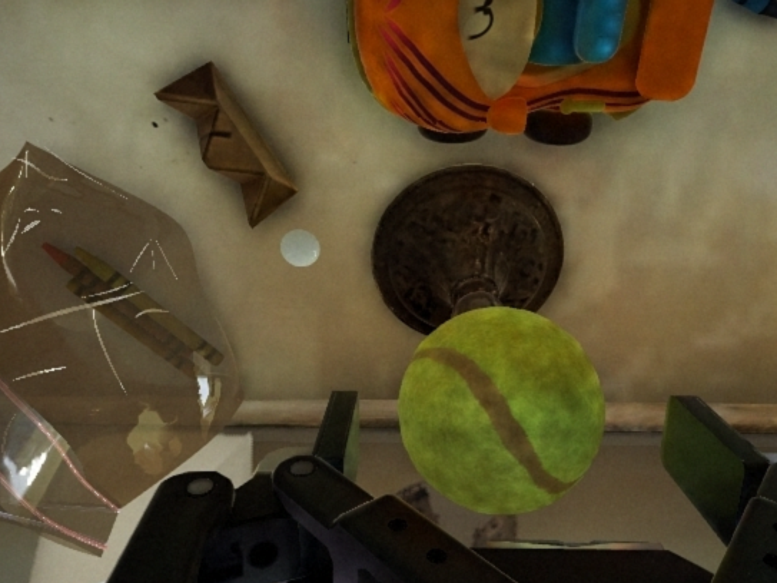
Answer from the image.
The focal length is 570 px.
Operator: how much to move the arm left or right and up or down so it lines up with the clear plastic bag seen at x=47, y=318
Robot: 159 mm to the left and 14 mm up
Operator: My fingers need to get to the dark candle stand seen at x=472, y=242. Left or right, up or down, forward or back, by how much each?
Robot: 1 mm to the left, 31 mm up and 97 mm forward
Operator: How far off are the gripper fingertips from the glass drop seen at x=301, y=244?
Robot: 140 mm
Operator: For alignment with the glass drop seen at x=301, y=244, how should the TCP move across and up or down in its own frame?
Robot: 81 mm to the left and 28 mm up
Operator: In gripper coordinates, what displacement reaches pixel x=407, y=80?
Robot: 30 mm to the left, 94 mm up and 50 mm forward
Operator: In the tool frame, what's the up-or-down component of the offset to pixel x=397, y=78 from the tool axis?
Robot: 96 mm up
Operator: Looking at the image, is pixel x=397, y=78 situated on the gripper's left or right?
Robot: Left
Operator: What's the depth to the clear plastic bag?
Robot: 204 mm
